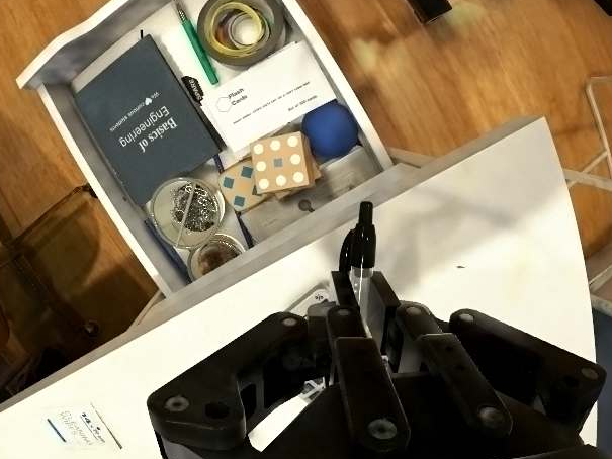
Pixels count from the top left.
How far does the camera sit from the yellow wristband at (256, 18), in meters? About 0.390 m.
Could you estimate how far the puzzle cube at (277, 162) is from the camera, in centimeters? 37.9 cm from the camera.
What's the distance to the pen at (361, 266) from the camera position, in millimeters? Depth: 155 mm.
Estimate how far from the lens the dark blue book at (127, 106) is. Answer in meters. Approximately 0.413 m.
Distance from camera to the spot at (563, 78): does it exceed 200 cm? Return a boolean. false
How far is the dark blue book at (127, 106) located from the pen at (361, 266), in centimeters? About 39.2 cm, straight-line.
